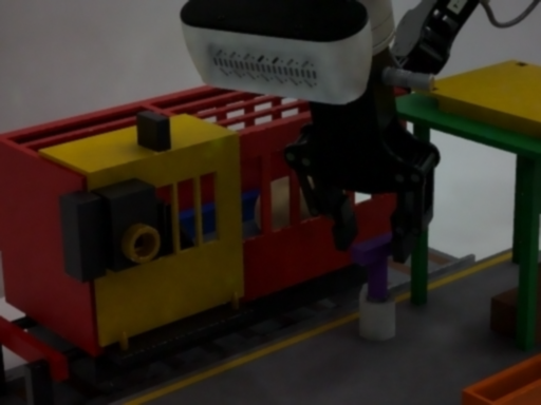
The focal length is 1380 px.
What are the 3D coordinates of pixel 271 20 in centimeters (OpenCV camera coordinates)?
(0.0, -8.6, 65.2)

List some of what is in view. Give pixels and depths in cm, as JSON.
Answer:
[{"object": "purple t-shaped toy", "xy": [361, 251], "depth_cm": 83.1}]

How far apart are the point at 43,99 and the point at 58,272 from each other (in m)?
0.278

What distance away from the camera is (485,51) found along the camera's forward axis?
171.3cm

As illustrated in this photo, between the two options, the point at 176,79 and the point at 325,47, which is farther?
the point at 176,79

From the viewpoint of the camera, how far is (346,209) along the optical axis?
83.9 cm

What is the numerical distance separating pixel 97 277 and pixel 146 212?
1.83 inches

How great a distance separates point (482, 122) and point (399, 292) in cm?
15.0

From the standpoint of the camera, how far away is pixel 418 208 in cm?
79.8

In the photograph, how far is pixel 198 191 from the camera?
32.87 inches

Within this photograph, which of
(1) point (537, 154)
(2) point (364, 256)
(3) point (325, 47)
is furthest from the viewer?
(2) point (364, 256)

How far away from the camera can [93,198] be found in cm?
77.3

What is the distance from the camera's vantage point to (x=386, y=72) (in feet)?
2.484

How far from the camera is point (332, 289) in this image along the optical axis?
95.7 centimetres

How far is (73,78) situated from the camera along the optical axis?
110.0cm

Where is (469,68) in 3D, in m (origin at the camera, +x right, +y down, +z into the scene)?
(0.242, -0.164, 1.685)

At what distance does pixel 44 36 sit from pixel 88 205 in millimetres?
330
